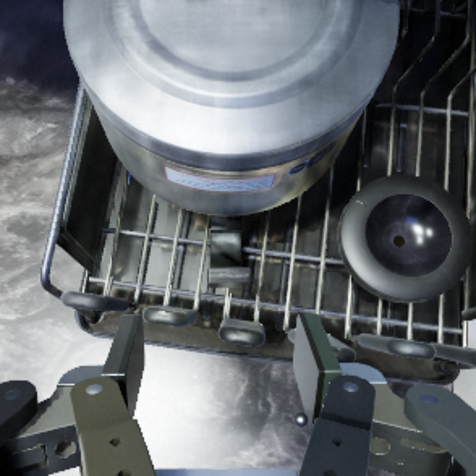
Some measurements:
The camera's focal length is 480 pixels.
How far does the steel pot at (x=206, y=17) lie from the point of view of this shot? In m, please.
From the viewpoint of this photo, the steel pot at (x=206, y=17) is 0.229 metres away.
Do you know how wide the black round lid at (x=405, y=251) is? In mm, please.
The black round lid at (x=405, y=251) is roughly 90 millimetres across.
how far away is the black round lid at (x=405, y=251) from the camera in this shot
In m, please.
The distance from the camera to the black round lid at (x=405, y=251) is 0.345 metres.
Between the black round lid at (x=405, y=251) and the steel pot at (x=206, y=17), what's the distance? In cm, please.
A string stretched from the black round lid at (x=405, y=251) to the steel pot at (x=206, y=17) would measure 21.1 centimetres.
